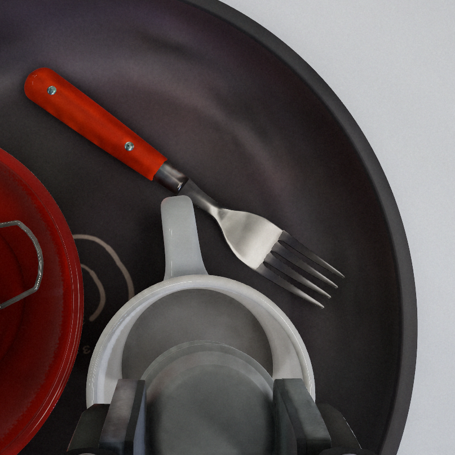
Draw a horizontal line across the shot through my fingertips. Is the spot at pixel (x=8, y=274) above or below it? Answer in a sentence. In the shot, the spot at pixel (x=8, y=274) is above the fingertips.
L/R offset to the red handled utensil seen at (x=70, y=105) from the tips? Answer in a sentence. Taken left-right from the claw, the red handled utensil seen at (x=70, y=105) is located 65 mm to the left.
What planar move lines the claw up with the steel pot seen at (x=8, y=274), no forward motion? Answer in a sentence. To center the steel pot seen at (x=8, y=274) on the tool axis, the gripper moves 86 mm to the left and 7 mm up.
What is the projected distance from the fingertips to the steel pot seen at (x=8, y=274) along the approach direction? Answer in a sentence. The forward offset of the steel pot seen at (x=8, y=274) from the gripper's fingertips along the gripper's axis is 140 mm.
